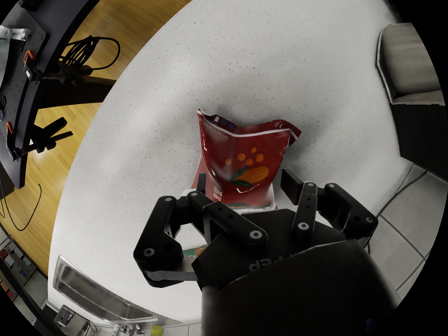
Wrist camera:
end effector aim correction toward the surface at (300, 25): 9 centimetres to the right and 20 centimetres up
measured fingertip distance to the surface at (208, 30): 18 centimetres
the surface at (129, 102) ahead of fingertips along the tool axis: 6 centimetres
gripper centering move for the surface at (129, 102): 14 centimetres to the left and 8 centimetres up
